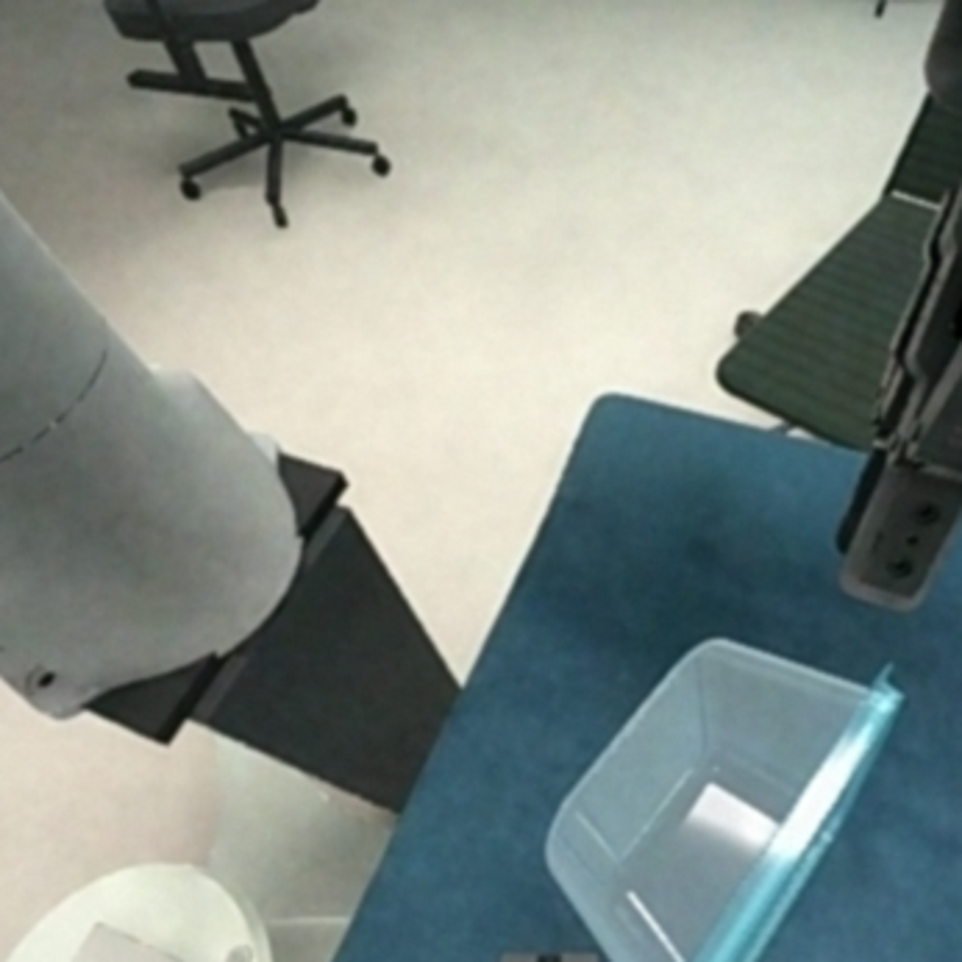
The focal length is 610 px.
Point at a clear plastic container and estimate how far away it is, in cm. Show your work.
Location: (732, 713)
Edges: (592, 933), (773, 656)
Apparent size = √((773 - 592)² + (933 - 656)²) = 331 px
True size ≈ 9.0 cm
Depth = focal length · true size / apparent size = 610 · 9.0 / 331 = 16.6 cm
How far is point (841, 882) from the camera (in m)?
0.257
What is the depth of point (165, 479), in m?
0.260
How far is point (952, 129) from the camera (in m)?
0.887
